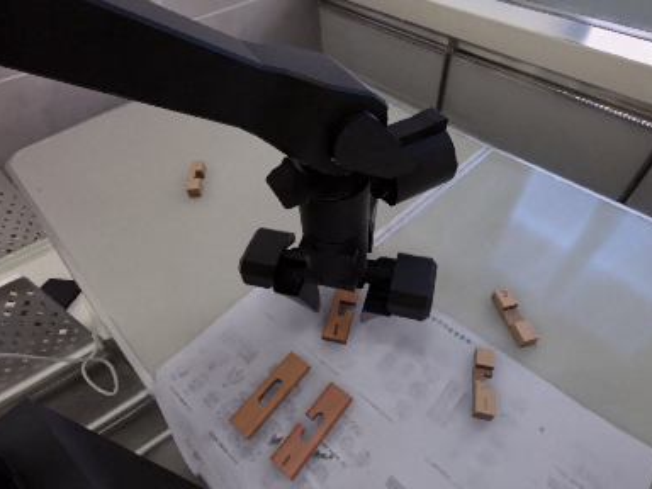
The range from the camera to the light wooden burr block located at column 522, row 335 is 40.5cm.
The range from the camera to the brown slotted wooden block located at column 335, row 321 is 44.0cm.
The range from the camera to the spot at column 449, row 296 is 46.3cm.
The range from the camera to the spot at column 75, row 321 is 66.3cm.
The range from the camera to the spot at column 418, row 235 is 52.8cm.
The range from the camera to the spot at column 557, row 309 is 44.1cm.
